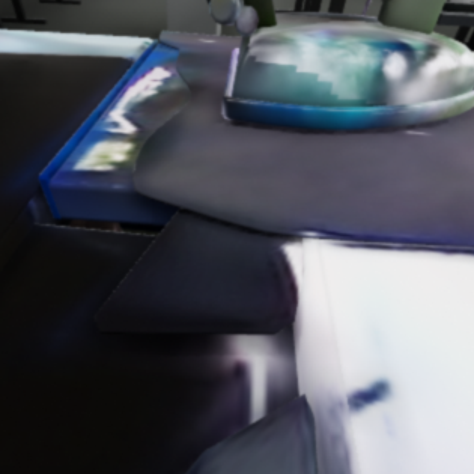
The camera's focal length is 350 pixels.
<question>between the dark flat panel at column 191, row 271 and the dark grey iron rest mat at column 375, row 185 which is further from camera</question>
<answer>the dark grey iron rest mat</answer>
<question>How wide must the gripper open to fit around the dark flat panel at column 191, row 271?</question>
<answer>86 millimetres</answer>
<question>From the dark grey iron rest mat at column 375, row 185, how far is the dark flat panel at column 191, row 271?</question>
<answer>133 millimetres</answer>
